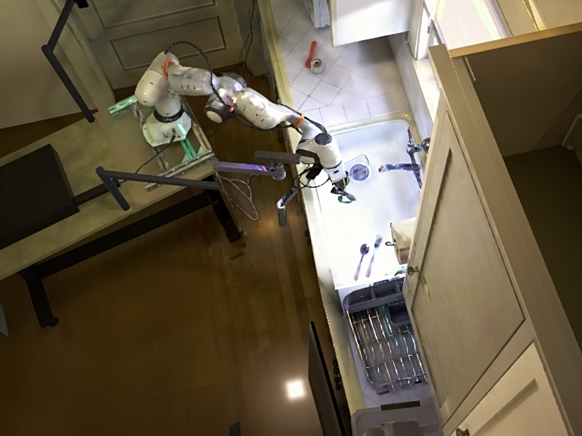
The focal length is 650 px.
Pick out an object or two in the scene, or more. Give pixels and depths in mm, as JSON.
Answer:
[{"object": "dark flat panel", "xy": [333, 413], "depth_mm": 2674}, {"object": "clear container", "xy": [363, 163], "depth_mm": 2969}, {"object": "tap spout", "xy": [409, 166], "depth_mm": 2590}, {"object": "cabinet door", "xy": [443, 300], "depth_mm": 1617}]

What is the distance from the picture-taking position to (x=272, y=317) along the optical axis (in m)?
3.478

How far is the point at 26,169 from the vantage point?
9.748ft

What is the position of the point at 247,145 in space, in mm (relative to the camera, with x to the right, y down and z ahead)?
(-265, -440, 3960)

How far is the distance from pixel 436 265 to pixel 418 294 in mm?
354

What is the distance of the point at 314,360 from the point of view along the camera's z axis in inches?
113.75

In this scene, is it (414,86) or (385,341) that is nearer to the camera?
(385,341)

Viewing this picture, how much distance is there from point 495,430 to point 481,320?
26.3 centimetres

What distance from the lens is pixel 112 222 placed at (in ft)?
9.548

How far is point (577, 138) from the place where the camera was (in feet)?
4.695

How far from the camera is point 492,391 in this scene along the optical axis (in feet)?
4.305

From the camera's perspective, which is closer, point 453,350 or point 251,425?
point 453,350

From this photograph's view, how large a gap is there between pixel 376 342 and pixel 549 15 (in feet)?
4.526

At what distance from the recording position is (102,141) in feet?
10.148

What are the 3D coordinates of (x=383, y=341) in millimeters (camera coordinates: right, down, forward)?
(345, 462, 2444)

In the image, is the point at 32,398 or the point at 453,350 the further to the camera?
the point at 32,398

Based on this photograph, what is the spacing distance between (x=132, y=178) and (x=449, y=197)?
157.9 cm

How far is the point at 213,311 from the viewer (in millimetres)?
3522
